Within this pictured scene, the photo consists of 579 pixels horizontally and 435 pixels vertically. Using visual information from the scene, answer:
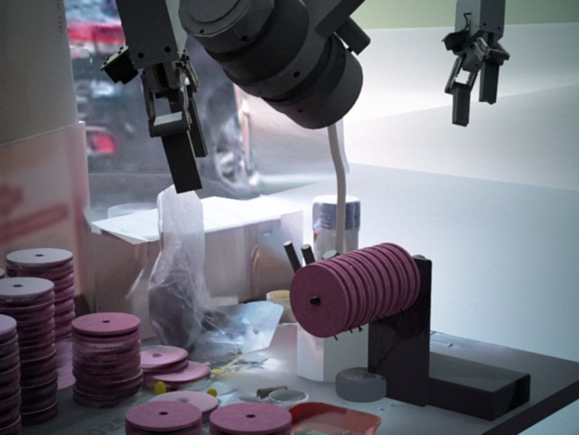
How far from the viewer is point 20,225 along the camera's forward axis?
1872mm

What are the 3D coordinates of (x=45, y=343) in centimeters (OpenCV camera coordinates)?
(-29.7, 15.3, 154.0)

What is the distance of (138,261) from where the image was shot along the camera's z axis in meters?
1.865

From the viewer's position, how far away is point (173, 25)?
41.28 inches

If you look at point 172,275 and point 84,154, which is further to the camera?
point 84,154

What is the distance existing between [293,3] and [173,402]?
2.457ft

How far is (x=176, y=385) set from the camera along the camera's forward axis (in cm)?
167.3

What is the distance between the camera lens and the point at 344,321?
1.458 m

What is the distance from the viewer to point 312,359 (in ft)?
5.616

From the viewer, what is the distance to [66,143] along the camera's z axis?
1931mm

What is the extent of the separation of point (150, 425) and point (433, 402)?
0.391 m

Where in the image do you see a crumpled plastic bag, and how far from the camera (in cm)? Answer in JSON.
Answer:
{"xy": [195, 320], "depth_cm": 180.3}

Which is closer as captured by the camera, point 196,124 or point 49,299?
point 196,124

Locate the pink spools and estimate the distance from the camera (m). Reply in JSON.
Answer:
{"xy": [357, 291], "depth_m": 1.472}

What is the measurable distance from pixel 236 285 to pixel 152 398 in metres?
0.454

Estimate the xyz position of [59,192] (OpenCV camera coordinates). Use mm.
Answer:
(-350, -38, 1927)

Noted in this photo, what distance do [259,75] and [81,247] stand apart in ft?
3.812

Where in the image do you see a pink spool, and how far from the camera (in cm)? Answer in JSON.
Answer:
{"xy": [106, 377], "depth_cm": 159.9}

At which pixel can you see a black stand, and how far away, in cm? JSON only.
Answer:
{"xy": [405, 376], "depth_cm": 161.9}

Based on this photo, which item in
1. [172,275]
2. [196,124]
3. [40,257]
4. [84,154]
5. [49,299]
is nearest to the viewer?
[196,124]

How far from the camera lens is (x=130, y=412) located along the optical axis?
4.773 ft
